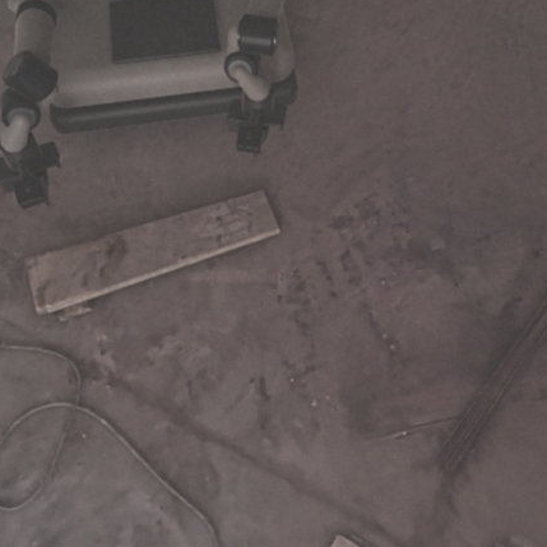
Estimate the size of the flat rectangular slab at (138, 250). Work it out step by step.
Actual size ≈ 43.5 cm
Opposite edges: (40, 284), (270, 205)
Apparent size = √((270 - 40)² + (284 - 205)²) = 243 px
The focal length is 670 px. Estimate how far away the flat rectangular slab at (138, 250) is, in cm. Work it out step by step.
Distance from the camera = focal length × actual size / apparent size = 670 × 43.5 / 243 = 119.9 cm
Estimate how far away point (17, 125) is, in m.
1.041
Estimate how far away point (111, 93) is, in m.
1.243
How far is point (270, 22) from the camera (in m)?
1.092
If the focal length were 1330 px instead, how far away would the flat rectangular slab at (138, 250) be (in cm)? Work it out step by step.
Distance from the camera = focal length × actual size / apparent size = 1330 × 43.5 / 243 = 238.1 cm
